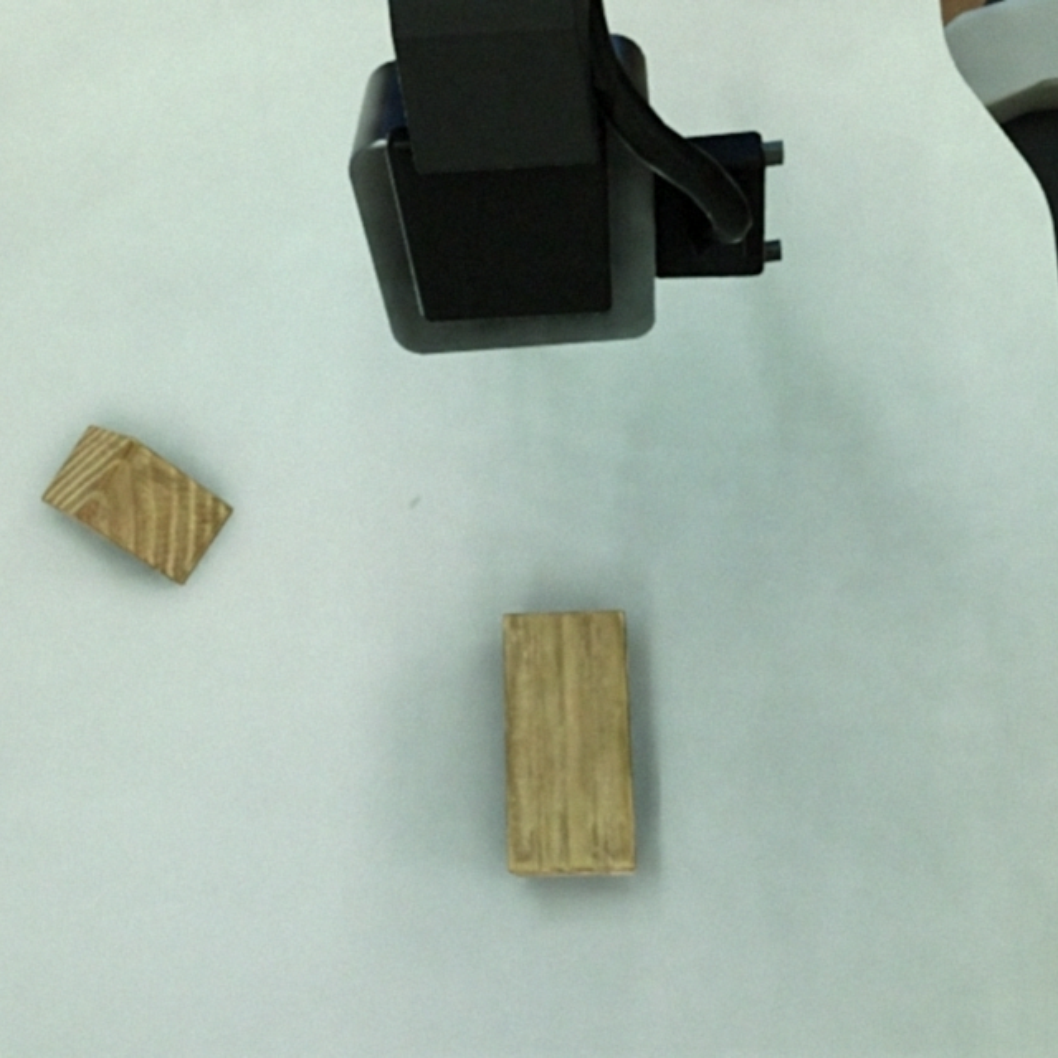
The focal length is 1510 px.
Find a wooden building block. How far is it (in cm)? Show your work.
Location: (561, 680)
Opposite edges: (563, 611), (572, 876)
Size in pixels = sqrt((572 - 563)**2 + (876 - 611)**2) = 265 px
Actual size ~ 6.1 cm
Depth = focal length * actual size / size in pixels = 1510 * 6.1 / 265 = 34.8 cm
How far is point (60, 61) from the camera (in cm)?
44.0
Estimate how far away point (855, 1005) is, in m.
0.36
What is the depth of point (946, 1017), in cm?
35.4
